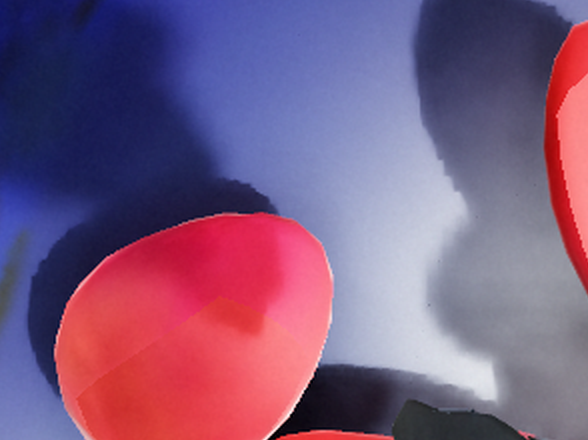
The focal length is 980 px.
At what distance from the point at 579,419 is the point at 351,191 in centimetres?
7.4

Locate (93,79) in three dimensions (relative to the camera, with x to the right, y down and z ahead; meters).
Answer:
(-0.042, -0.030, 0.205)

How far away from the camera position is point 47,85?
204mm

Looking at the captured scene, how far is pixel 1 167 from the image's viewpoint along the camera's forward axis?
0.206 meters

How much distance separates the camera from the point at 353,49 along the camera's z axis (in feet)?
0.684

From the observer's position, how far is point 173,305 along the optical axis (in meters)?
0.189

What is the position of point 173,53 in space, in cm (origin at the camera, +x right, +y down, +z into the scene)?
(-2.6, -3.5, 20.5)

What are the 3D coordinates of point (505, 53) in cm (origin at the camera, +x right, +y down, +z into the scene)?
(4.4, -3.5, 21.2)

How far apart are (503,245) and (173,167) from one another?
0.074 m

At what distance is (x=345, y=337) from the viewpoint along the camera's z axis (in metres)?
0.218

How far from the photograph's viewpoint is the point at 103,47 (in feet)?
0.668

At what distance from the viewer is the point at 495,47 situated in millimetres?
211

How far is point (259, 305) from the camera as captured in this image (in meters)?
0.190

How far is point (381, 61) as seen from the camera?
21.0 centimetres
